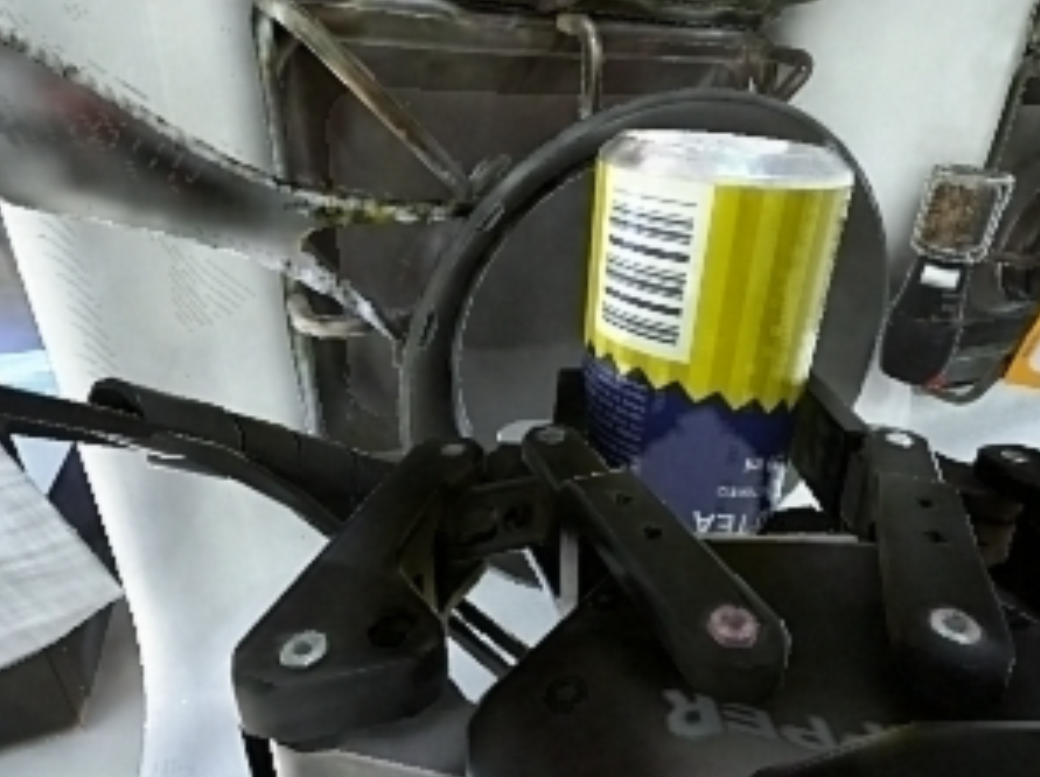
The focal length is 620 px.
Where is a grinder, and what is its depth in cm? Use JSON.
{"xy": [961, 194], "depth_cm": 32.4}
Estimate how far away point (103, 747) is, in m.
0.47
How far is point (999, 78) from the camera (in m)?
0.34
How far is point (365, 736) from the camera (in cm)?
7.1
